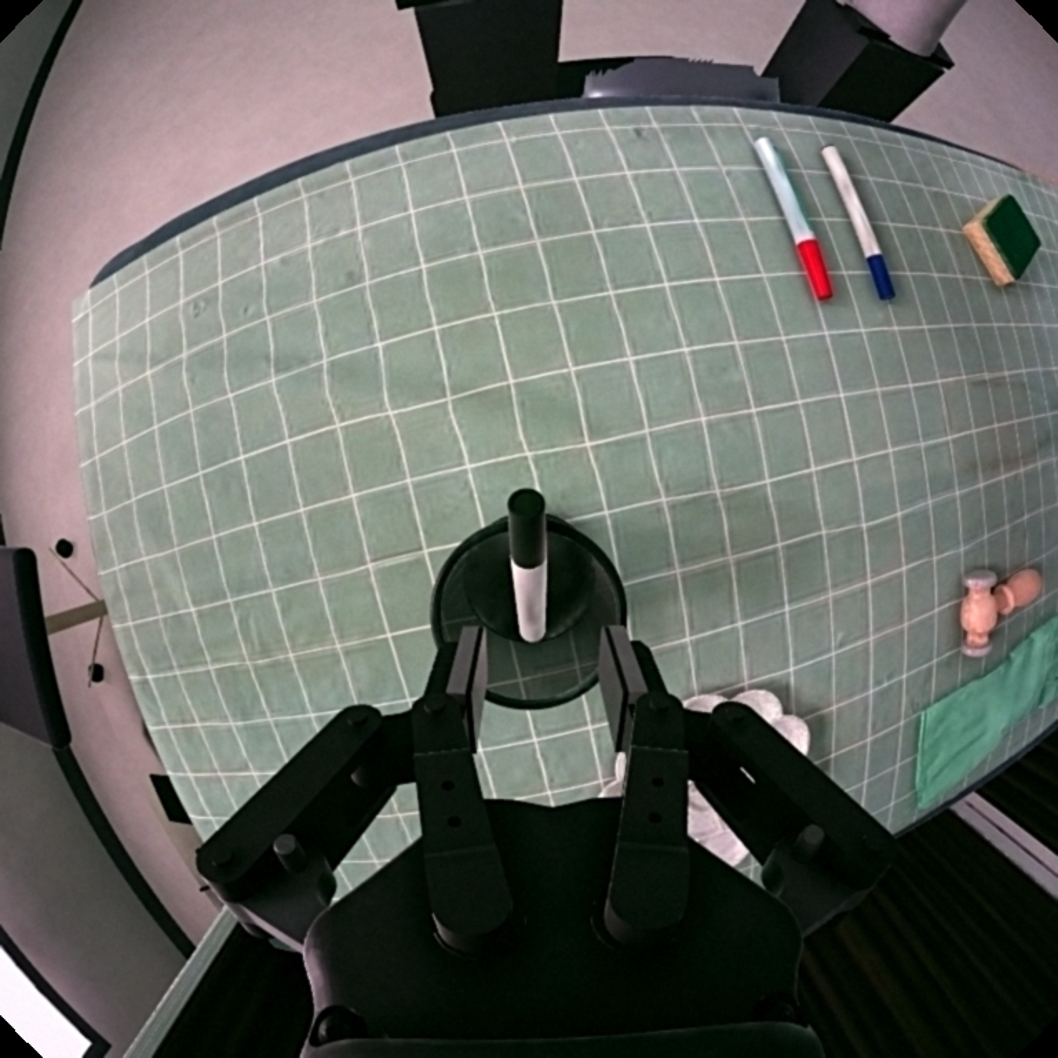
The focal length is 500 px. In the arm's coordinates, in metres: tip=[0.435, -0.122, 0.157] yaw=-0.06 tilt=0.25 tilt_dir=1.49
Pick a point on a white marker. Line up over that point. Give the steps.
White marker: pixel (528, 608)
Going straight down, the gripper lands at: (537, 597)
Gap right in the image ≈ -0.006 m
Gap up in the image ≈ -0.008 m
Image right, in the arm's axes = (cos(yaw), sin(yaw)) = (cos(-0.06), sin(-0.06)) = (0.998, -0.060)
Image up, in the arm's axes = (-sin(yaw), cos(yaw)) = (0.060, 0.998)
Move = gap right × image right + gap up × image up = -0.006 × (0.998, -0.060) + (-0.008) × (0.060, 0.998) = (-0.006, -0.008) m
Target = tip + move = (0.435, -0.122) + (-0.006, -0.008) = (0.429, -0.130) m
Distance to move = √((-0.006)² + (-0.008)²) = 0.010 m
Lined up before moving (within 0.02 m)? 0.010 < 0.02, so yes
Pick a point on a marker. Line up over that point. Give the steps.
Marker: pixel (799, 218)
Going straight down, the gripper lands at: (537, 597)
Gap right in the image ≈ 0.193 m
Gap up in the image ≈ 0.256 m
Image right, in the arm's axes = (cos(yaw), sin(yaw)) = (cos(-0.06), sin(-0.06)) = (0.998, -0.060)
Image up, in the arm's axes = (-sin(yaw), cos(yaw)) = (0.060, 0.998)
Move = gap right × image right + gap up × image up = 0.193 × (0.998, -0.060) + 0.256 × (0.060, 0.998) = (0.208, 0.244) m
Target = tip + move = (0.435, -0.122) + (0.208, 0.244) = (0.643, 0.122) m
Distance to move = √(0.208² + 0.244²) = 0.321 m
Lined up before moving (within 0.02 m)? 0.321 ≥ 0.02, so no
